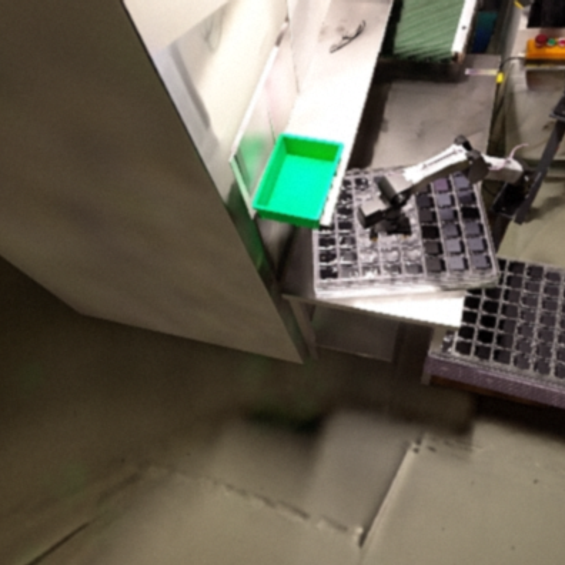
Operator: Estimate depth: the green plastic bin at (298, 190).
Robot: 1.30 m, roughly.
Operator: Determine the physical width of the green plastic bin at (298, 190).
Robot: It's about 0.18 m across.
